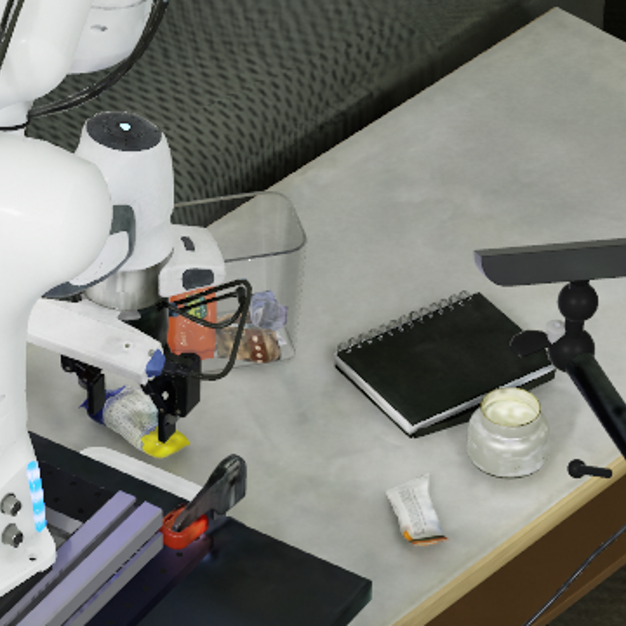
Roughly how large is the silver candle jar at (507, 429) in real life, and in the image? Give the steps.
Real span ≈ 9.2 cm
Opposite edges: (507, 388), (507, 479)
Apparent span = 479 - 388 = 91 px
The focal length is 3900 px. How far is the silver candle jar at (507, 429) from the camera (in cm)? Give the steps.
Depth = focal length * real span / apparent span = 3900 * 9.2 / 91 = 394.3 cm
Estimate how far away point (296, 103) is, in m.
4.422
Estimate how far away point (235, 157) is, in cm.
434.7
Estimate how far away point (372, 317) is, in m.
4.022
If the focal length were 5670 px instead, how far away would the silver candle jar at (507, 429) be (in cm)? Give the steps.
Depth = focal length * real span / apparent span = 5670 * 9.2 / 91 = 573.2 cm
